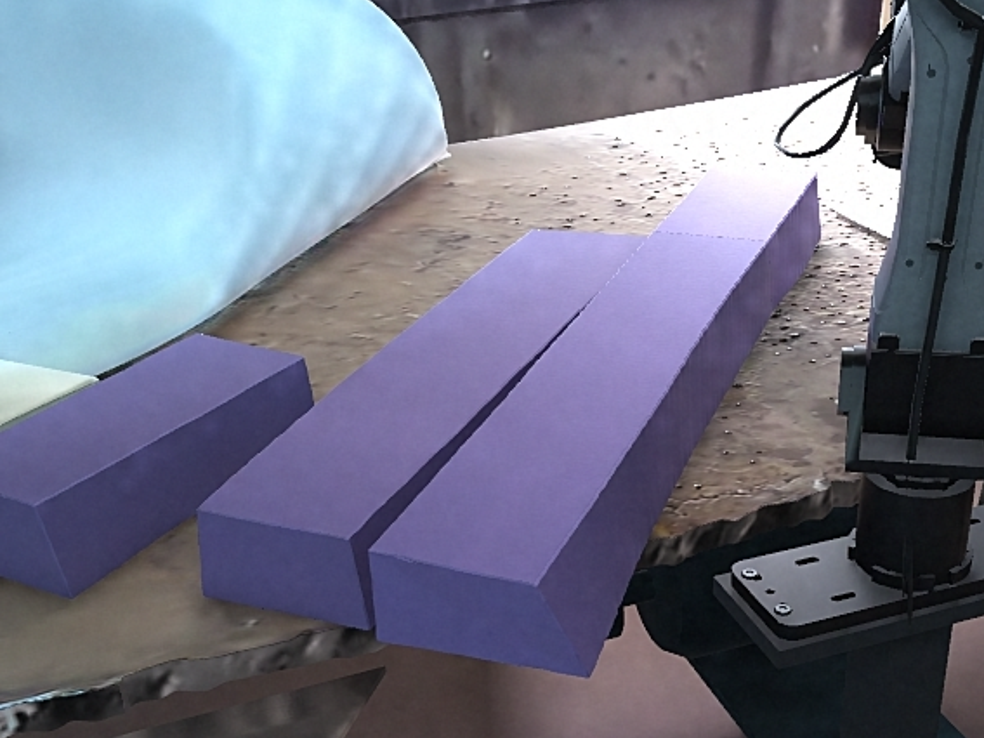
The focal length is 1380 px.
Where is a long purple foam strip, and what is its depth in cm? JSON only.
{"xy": [516, 518], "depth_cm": 76.3}
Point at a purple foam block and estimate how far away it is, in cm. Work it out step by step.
Location: (733, 191)
Endpoints: (699, 180), (811, 253)
Span in the image = sqrt((811 - 699)^2 + (253 - 180)^2) = 134 px
True span: about 12.4 cm
Depth = focal length * true span / span in the image = 1380 * 12.4 / 134 = 127.7 cm
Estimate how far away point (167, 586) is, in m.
0.82
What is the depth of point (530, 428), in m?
0.85
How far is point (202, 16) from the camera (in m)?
1.15
